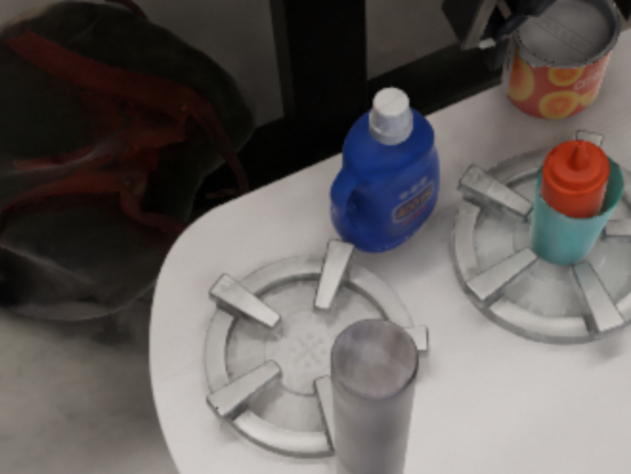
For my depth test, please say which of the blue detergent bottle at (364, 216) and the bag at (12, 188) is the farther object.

bag

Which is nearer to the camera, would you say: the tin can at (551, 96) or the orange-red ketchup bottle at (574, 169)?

orange-red ketchup bottle

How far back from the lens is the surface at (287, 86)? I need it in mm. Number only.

1184

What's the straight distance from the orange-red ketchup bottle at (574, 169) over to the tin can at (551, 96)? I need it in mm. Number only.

132

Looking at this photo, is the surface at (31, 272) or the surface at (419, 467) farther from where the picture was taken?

surface at (31, 272)

